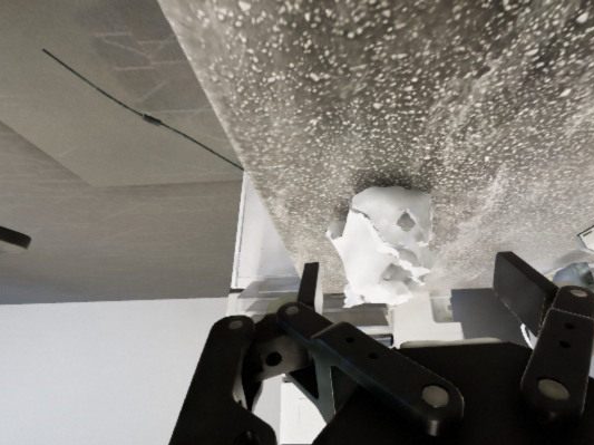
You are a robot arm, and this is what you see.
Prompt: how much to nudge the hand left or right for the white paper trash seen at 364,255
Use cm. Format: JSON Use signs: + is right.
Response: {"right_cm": -1.1}

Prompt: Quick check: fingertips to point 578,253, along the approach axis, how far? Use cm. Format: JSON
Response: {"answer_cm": 25.3}

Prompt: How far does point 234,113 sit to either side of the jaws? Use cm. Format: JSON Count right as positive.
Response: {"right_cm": -9.2}

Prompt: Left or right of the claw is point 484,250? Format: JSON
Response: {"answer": "right"}

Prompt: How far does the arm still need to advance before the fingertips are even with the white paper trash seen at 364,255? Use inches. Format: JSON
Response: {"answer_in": 3.2}

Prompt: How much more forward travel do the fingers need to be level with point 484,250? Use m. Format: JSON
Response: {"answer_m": 0.234}

